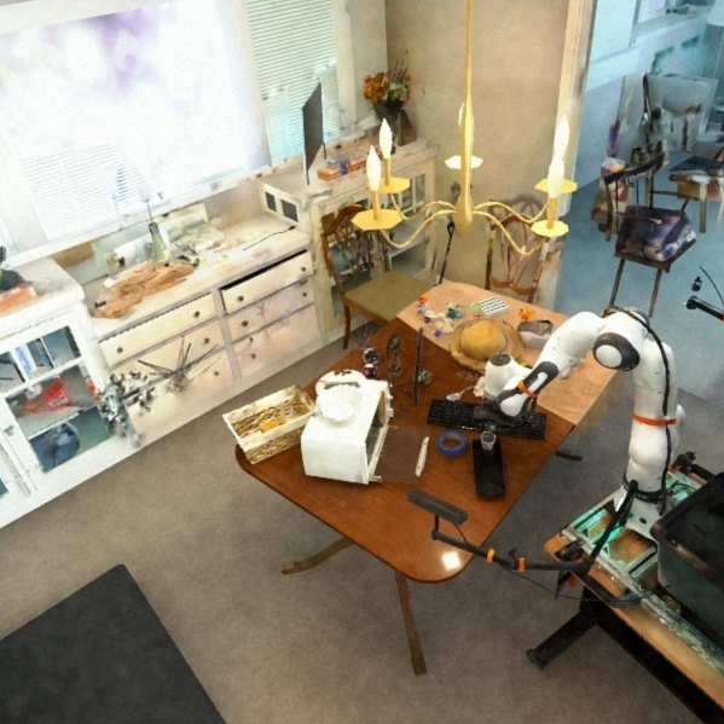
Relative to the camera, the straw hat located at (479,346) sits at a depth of 259 centimetres.
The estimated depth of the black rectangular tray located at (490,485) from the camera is 211 centimetres.
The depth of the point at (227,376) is 370 centimetres.
